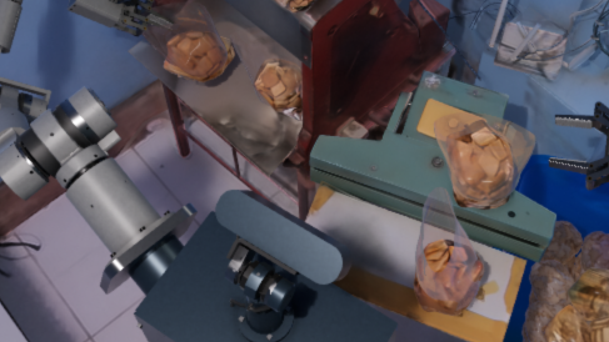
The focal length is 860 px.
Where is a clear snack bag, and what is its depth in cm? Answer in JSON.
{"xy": [493, 170], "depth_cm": 140.3}
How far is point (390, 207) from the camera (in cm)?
163.4
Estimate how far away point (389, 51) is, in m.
1.839
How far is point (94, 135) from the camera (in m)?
1.186
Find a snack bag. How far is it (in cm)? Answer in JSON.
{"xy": [206, 60], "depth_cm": 179.4}
